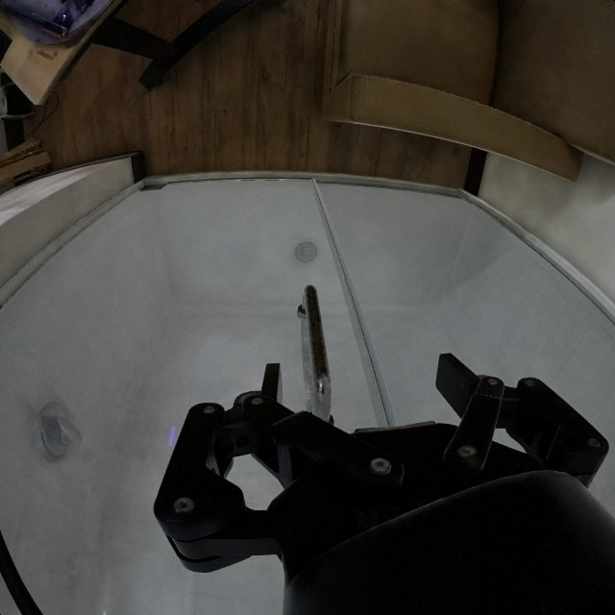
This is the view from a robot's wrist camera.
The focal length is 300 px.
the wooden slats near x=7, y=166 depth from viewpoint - 75.1cm
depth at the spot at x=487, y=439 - 6.9cm
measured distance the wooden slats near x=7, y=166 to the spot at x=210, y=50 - 105.8cm
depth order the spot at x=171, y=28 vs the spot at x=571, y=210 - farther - The spot at x=171, y=28
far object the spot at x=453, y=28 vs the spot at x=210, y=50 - The spot at x=210, y=50
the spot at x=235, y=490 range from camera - 6.4cm
